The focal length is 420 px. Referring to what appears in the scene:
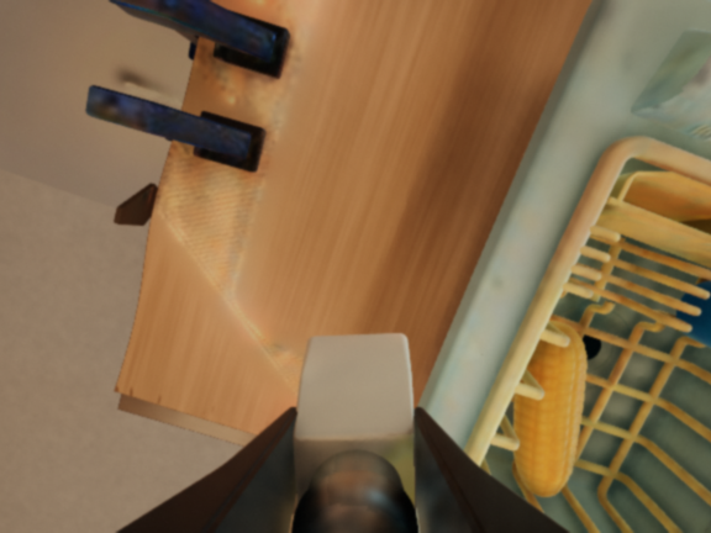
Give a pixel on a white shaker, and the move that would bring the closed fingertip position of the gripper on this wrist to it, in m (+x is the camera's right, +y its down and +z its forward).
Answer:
(368, 487), offset (0.003, 0.002, -0.031)

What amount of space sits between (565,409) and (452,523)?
158mm

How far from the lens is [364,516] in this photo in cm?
7.7

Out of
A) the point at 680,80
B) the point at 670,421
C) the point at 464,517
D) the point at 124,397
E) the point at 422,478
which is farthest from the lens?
the point at 124,397

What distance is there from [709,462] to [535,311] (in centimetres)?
13.7

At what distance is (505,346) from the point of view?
0.569 feet

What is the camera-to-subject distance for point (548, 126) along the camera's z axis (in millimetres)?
156

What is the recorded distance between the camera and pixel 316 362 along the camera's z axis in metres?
0.128

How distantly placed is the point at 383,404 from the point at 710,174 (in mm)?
148

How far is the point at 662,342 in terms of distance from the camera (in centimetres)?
22.6

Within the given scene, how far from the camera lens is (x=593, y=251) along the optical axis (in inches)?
6.17

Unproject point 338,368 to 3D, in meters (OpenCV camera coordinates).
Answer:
(-0.005, 0.030, 0.124)

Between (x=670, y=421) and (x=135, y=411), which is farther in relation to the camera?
(x=135, y=411)

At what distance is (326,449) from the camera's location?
9.5cm

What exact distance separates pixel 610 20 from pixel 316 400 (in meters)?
0.164

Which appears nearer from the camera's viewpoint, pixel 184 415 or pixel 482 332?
pixel 482 332

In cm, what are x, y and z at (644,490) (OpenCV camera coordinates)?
(16.3, 12.6, 23.0)

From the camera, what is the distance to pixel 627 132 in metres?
0.155
